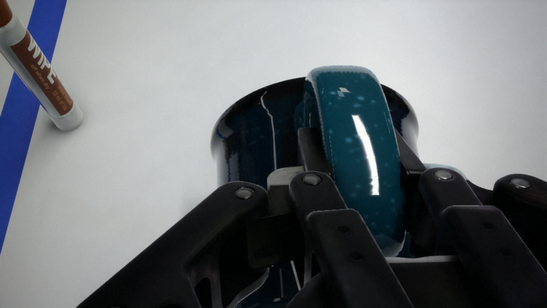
### how much to nudge the hand left or right for the brown marker @ (62, 105)
Round it.
left by 6 in

### From the tips of the fingers, how far forward along the approach axis is the brown marker @ (62, 105)? Round it.
around 5 in

